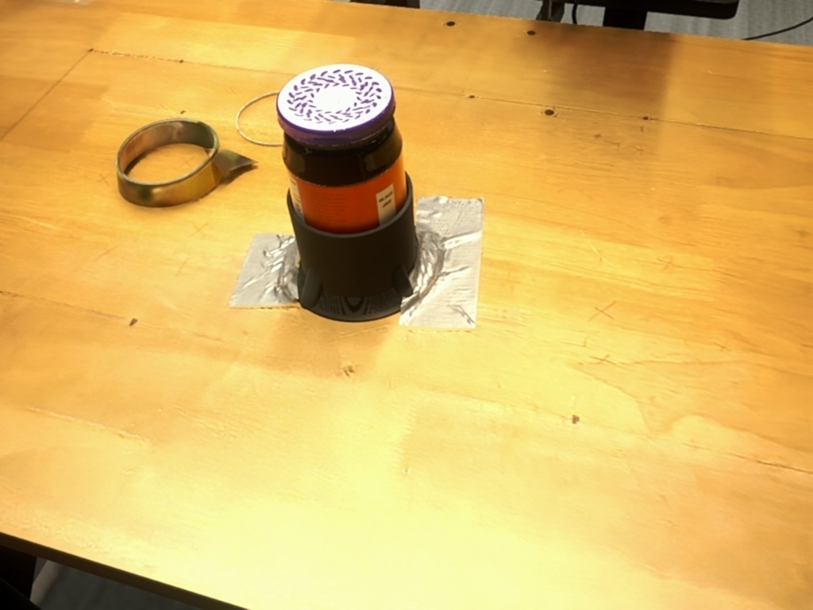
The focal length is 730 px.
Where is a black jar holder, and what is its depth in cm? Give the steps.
Pixel: (347, 290)
Edge pixels: (300, 256), (418, 242)
Apparent size = sqrt((418 - 300)^2 + (256 - 242)^2) = 119 px
Real size: about 7.9 cm
Distance = focal length * real size / apparent size = 730 * 7.9 / 119 = 48.5 cm
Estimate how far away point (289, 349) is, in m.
0.462
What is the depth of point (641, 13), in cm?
120.8
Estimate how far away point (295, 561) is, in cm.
37.2
